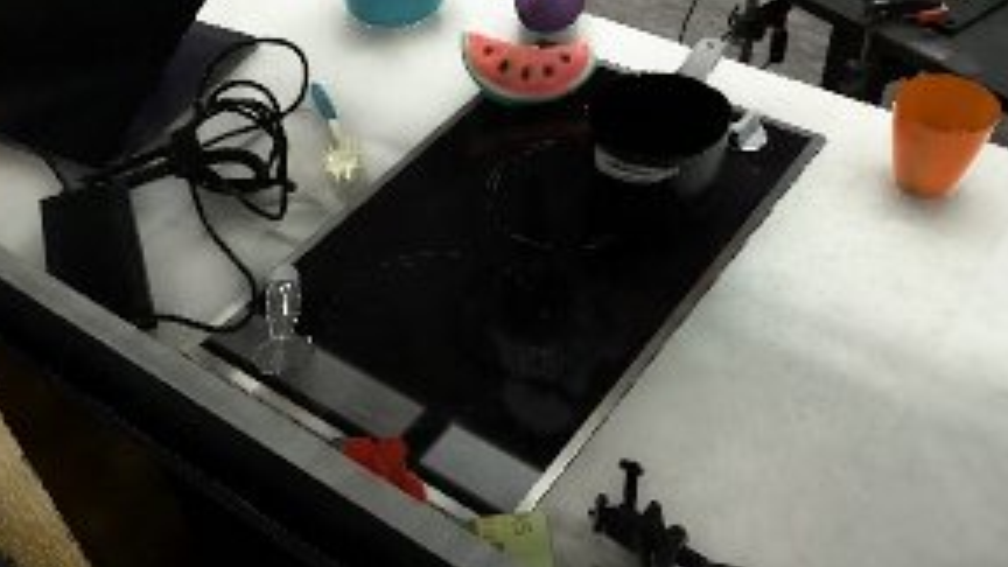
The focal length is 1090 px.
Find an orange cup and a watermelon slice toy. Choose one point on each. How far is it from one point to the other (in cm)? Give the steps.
Orange cup: at (929, 162), depth ≈ 85.3 cm
Watermelon slice toy: at (533, 64), depth ≈ 98.1 cm
Difference in the image plane ≈ 31.8 cm
Depth difference = 98.1 - 85.3 = 12.8 cm
Distance = sqrt(difference in the image plane^2 + depth difference^2) = sqrt(31.8^2 + 12.8^2) = 34.3 cm
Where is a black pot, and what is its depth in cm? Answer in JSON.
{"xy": [670, 148], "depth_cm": 94.5}
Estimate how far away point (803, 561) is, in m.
0.672
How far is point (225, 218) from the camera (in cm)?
93.5
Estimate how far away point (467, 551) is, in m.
0.581
